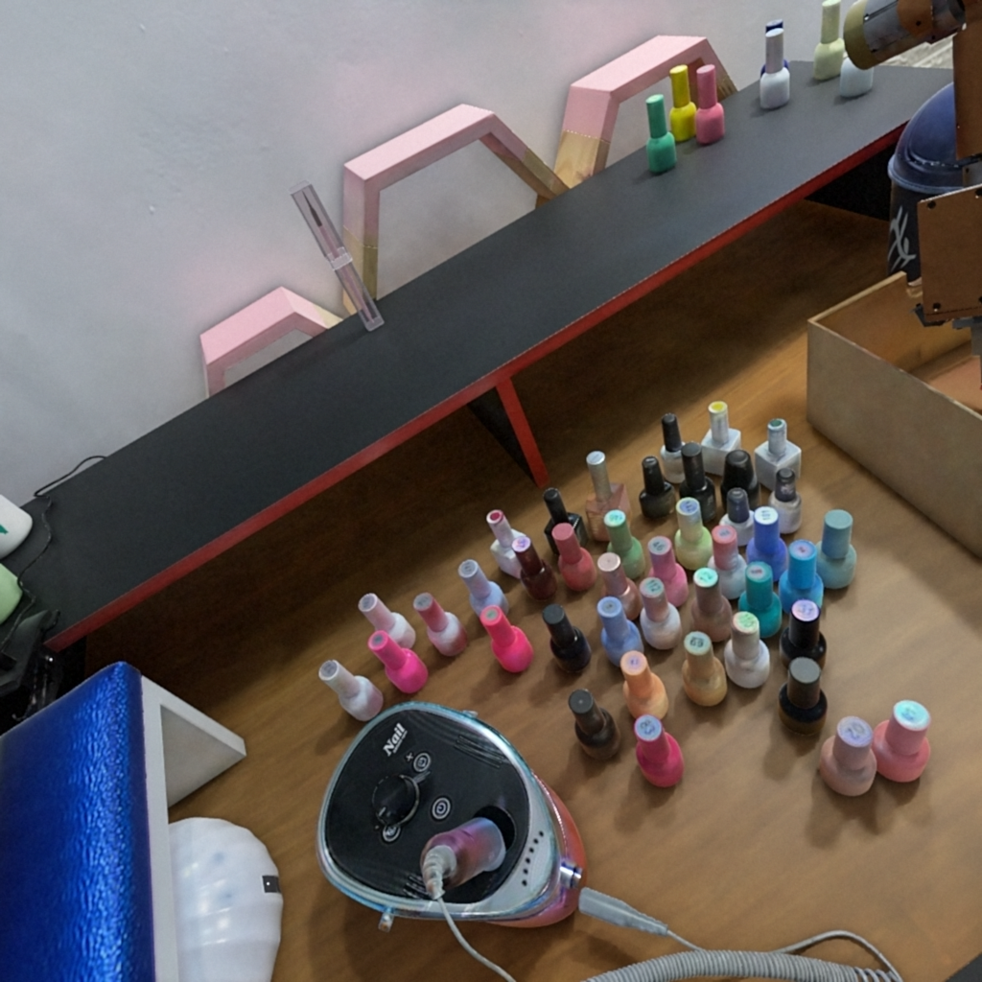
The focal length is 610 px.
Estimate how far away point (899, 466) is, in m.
0.522
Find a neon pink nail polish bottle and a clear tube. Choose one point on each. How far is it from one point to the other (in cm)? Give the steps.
Neon pink nail polish bottle: pixel (506, 652), depth ≈ 52.6 cm
Clear tube: pixel (317, 219), depth ≈ 60.7 cm
Offset in the image plane ≈ 45.1 cm
Depth offset = 60.7 - 52.6 = 8.1 cm
Straight-line distance = sqrt(offset in the image plane^2 + depth offset^2) = sqrt(45.1^2 + 8.1^2) = 45.8 cm
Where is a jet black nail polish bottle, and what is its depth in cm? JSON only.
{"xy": [563, 638], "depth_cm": 49.6}
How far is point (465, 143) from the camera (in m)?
0.696
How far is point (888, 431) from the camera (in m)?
0.514
